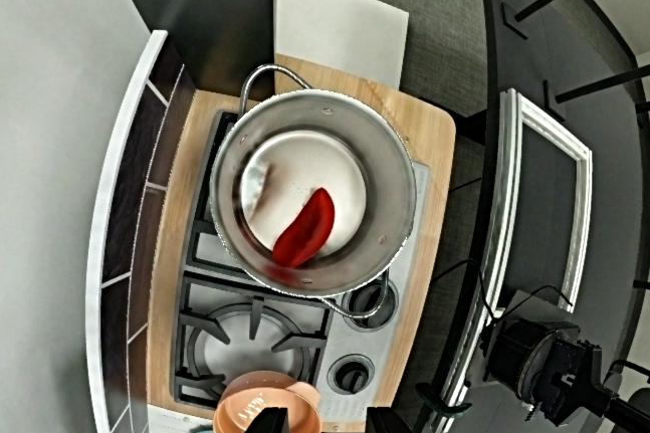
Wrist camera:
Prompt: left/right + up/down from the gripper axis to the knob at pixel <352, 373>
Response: right 2.7 centimetres, then down 3.3 centimetres

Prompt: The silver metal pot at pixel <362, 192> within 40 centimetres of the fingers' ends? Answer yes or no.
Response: yes

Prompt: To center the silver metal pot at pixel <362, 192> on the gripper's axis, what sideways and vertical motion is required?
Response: right 3.1 centimetres, then up 13.6 centimetres

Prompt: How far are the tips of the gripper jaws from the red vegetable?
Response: 13.2 centimetres

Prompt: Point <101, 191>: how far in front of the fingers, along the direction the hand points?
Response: 0.6 centimetres

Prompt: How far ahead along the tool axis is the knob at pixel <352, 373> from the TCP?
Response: 12.2 centimetres

